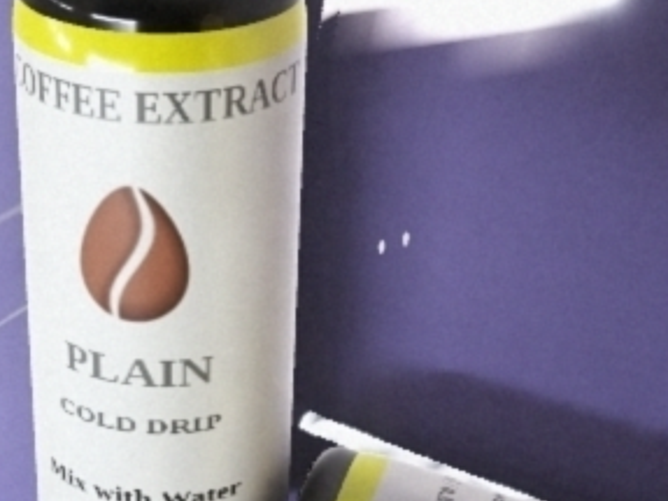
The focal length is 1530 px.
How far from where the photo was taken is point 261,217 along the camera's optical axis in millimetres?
123

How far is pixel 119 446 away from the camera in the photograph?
0.423ft

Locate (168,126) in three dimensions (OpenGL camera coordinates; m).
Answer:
(-0.013, 0.009, -0.115)

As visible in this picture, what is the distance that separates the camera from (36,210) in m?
0.124

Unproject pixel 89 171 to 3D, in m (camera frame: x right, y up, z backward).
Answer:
(-0.019, 0.006, -0.118)

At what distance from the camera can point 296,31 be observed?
0.393ft

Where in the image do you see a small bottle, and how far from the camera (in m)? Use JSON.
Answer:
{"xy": [187, 92], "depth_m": 0.114}

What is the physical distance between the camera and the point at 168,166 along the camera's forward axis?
4.59 inches

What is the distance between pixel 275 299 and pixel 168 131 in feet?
0.066

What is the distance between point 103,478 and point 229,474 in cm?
1.1

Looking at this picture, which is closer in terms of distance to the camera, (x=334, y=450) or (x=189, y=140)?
(x=189, y=140)

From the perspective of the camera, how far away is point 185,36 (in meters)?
0.112

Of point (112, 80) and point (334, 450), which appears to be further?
point (334, 450)

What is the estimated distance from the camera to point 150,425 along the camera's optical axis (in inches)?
5.02

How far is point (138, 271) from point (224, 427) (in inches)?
0.68

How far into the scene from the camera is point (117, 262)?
12.1 centimetres
